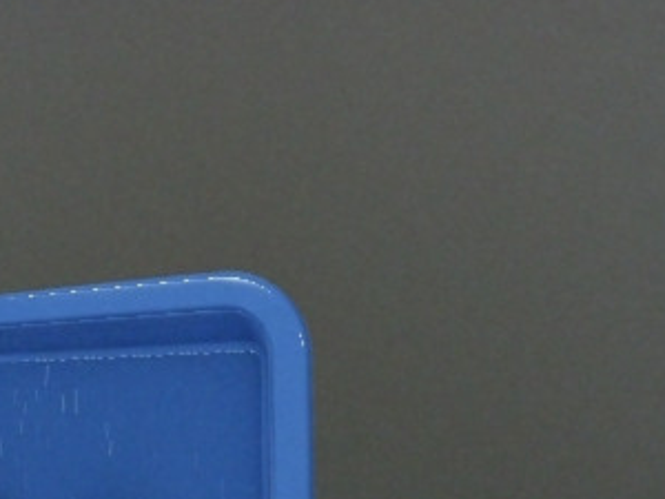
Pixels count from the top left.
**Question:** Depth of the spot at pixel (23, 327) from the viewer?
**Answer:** Around 29.5cm.

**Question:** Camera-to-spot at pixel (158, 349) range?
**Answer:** Around 29.6cm.

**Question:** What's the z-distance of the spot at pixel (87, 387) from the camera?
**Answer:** Around 30.2cm.

